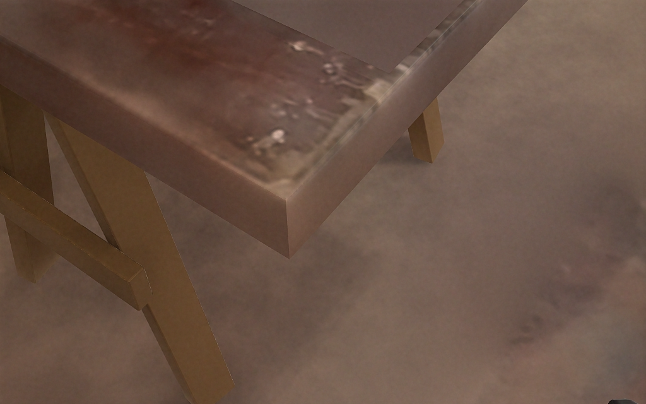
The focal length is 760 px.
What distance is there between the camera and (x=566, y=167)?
1305mm

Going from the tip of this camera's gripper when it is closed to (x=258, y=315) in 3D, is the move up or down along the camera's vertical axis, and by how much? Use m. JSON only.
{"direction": "down", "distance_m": 0.130}

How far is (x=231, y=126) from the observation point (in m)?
0.30

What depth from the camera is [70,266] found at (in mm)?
1156

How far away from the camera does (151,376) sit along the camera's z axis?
40.99 inches

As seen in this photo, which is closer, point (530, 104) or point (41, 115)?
point (41, 115)

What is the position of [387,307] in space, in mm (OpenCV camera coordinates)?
(96, 156, 1117)

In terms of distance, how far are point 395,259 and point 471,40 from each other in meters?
0.82

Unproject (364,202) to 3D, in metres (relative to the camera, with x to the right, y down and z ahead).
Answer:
(0.068, 0.001, 1.247)

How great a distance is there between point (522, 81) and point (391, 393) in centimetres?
70.7

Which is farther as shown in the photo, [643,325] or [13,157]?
[643,325]

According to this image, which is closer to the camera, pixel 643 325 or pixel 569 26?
pixel 643 325

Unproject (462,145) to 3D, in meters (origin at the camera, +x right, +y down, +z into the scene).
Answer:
(0.246, -0.100, 1.335)

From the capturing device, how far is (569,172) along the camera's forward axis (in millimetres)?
1298

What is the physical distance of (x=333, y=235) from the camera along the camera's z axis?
1.20 meters

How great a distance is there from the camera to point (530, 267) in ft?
3.83

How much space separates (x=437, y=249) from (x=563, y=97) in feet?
1.47

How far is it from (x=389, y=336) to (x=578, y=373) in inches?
10.49

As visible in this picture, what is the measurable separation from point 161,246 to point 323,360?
1.073 ft

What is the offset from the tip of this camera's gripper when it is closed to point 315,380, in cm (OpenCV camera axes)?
(-1.1, 21.0, 93.0)

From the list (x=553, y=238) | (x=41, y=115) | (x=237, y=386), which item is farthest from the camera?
(x=553, y=238)

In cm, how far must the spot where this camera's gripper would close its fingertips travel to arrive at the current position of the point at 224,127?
20.7

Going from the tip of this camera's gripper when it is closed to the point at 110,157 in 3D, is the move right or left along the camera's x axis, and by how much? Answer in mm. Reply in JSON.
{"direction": "left", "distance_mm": 214}

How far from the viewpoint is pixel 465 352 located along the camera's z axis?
42.16 inches

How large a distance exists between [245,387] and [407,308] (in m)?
0.26

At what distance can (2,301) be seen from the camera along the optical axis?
1.11m

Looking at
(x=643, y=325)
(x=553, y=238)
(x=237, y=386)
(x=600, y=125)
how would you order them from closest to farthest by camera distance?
(x=237, y=386)
(x=643, y=325)
(x=553, y=238)
(x=600, y=125)
